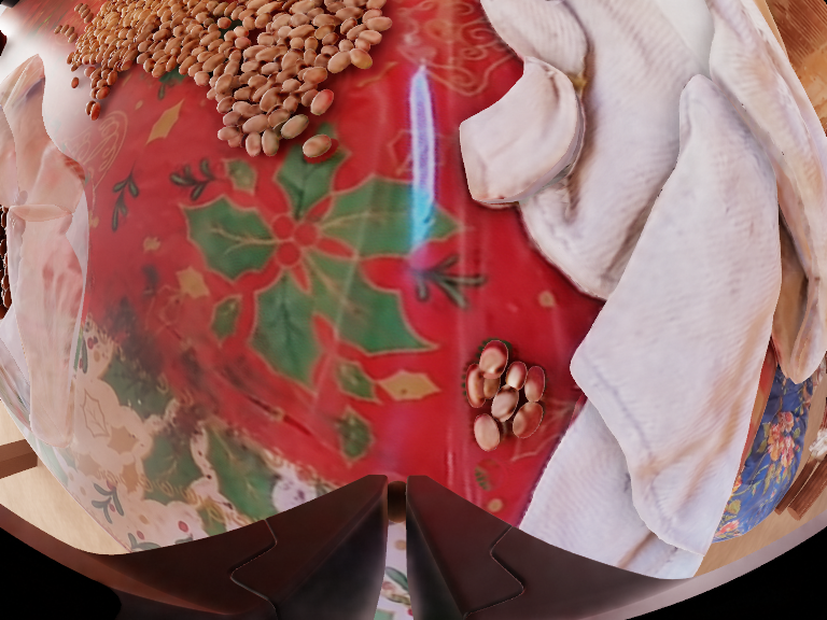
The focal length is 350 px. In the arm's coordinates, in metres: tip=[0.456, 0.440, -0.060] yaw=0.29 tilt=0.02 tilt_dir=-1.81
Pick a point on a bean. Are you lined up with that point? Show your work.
Bean: at (534, 383)
Where the gripper would land: (400, 449)
Offset right in the image ≈ 0.037 m
Offset up in the image ≈ 0.020 m
Image right, in the arm's axes = (cos(yaw), sin(yaw)) = (cos(0.29), sin(0.29)) = (0.958, 0.286)
Image up, in the arm's axes = (-sin(yaw), cos(yaw)) = (-0.286, 0.958)
Move = offset right × image right + offset up × image up = 0.037 × (0.958, 0.286) + 0.020 × (-0.286, 0.958) = (0.030, 0.030) m
New position = tip + move = (0.456, 0.440) + (0.030, 0.030) = (0.486, 0.470) m
Distance to move = √(0.030² + 0.030²) = 0.042 m
Lined up (within 0.02 m)? 0.042 ≥ 0.02, so no
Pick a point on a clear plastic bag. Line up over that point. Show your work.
Clear plastic bag: at (39, 385)
Where the gripper would land: (400, 449)
Offset right in the image ≈ -0.155 m
Offset up in the image ≈ 0.009 m
Image right, in the arm's axes = (cos(yaw), sin(yaw)) = (cos(0.29), sin(0.29)) = (0.958, 0.286)
Image up, in the arm's axes = (-sin(yaw), cos(yaw)) = (-0.286, 0.958)
Move = offset right × image right + offset up × image up = -0.155 × (0.958, 0.286) + 0.009 × (-0.286, 0.958) = (-0.151, -0.036) m
New position = tip + move = (0.456, 0.440) + (-0.151, -0.036) = (0.305, 0.404) m
Distance to move = √((-0.151)² + (-0.036)²) = 0.155 m
Lined up before the move (within 0.02 m)? 0.155 ≥ 0.02, so no
